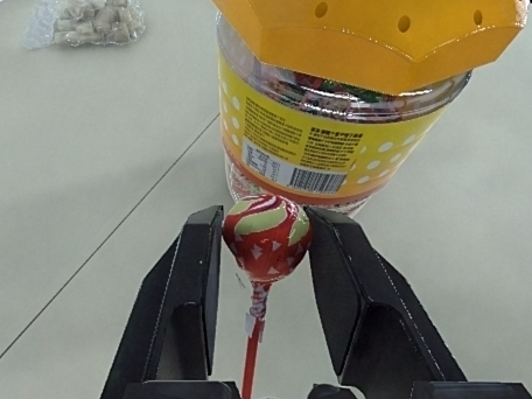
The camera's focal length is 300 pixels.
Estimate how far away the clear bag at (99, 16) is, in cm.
42.2
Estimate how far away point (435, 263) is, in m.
0.277
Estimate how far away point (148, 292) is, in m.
0.066
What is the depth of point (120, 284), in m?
0.259
